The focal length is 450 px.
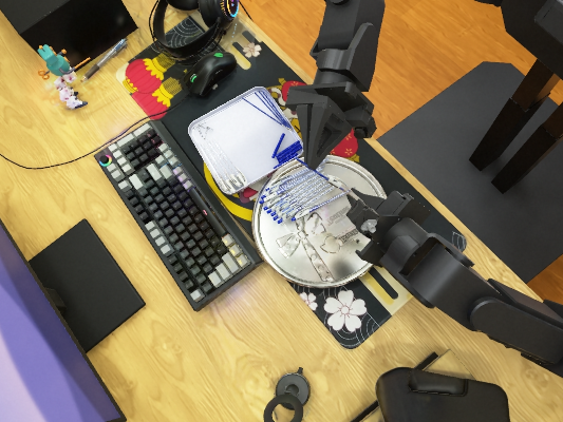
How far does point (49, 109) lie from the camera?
998 millimetres

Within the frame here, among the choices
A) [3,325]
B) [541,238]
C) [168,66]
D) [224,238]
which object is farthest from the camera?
[541,238]

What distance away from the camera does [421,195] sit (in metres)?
0.83

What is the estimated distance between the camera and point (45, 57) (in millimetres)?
863

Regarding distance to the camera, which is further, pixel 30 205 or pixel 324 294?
pixel 30 205

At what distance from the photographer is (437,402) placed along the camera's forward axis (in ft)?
1.97

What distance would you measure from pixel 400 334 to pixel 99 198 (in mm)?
633

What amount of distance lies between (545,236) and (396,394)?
0.91 metres

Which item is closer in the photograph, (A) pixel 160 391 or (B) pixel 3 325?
(B) pixel 3 325

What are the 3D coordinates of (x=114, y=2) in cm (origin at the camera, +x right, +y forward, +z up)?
(-34.6, 95.2, 43.4)

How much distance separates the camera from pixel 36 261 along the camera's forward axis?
879mm

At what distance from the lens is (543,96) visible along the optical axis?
1.01 metres

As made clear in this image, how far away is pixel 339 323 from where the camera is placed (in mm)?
782

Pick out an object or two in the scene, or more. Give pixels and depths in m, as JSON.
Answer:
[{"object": "black mouse", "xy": [201, 72], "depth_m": 0.935}, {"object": "white rectangular tray", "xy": [238, 128], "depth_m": 0.922}, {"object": "keyboard", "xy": [146, 166], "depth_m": 0.898}, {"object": "round metal tray", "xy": [323, 240], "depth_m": 0.829}]

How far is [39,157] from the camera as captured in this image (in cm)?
96.3

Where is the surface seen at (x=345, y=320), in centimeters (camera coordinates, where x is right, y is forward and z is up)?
(11.3, 78.3, -19.1)

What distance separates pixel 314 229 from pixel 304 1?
4.743ft

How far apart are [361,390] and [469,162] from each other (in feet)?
2.88
